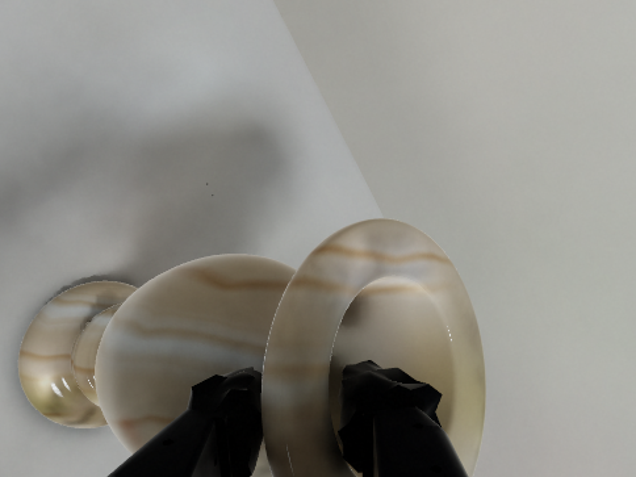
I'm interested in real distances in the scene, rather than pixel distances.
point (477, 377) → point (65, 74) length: 26cm
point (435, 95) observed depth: 66cm
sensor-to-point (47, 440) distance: 22cm
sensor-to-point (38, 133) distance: 23cm
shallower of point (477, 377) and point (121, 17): point (477, 377)
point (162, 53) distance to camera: 29cm
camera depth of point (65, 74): 25cm
